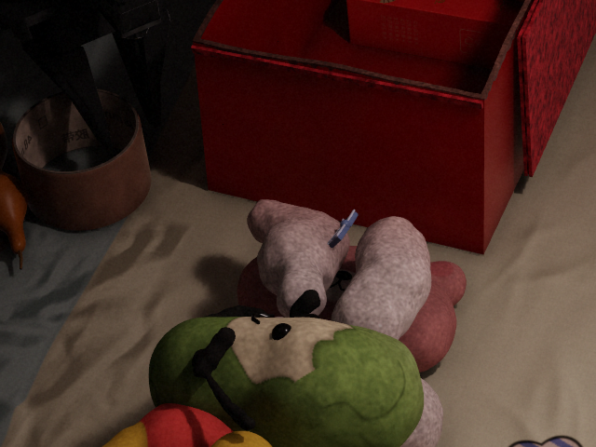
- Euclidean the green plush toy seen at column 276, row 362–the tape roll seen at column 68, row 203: 27.8 cm.
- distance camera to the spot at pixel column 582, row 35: 117.1 cm.
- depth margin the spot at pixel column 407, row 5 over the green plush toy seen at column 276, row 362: 31.0 cm.
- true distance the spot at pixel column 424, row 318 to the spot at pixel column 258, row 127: 16.5 cm.
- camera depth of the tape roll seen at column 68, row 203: 112.8 cm.
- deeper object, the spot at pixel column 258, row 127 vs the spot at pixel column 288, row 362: The spot at pixel column 258, row 127.
